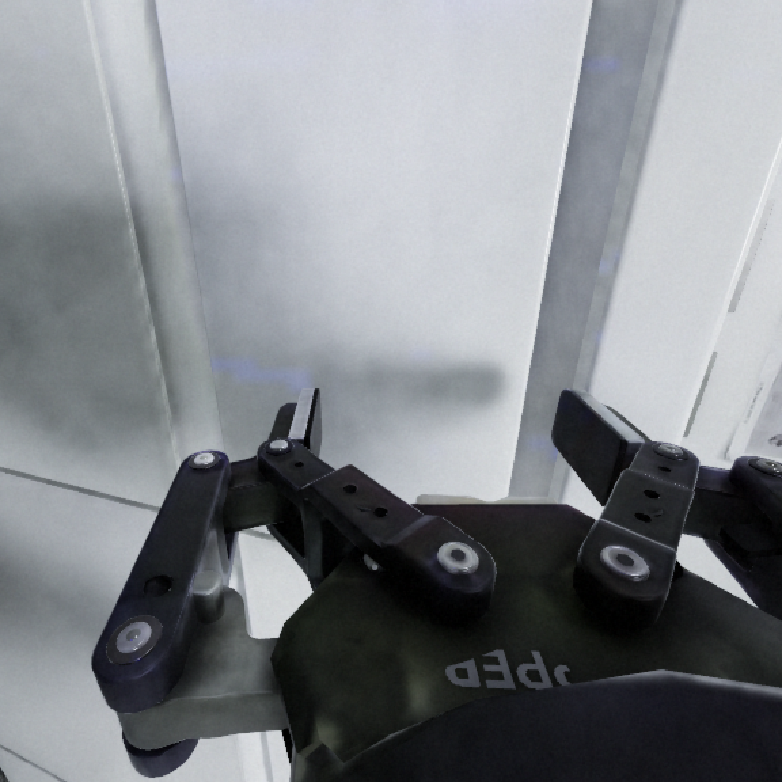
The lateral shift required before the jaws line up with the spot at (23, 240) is 217 millimeters left.
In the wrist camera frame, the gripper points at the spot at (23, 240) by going up.
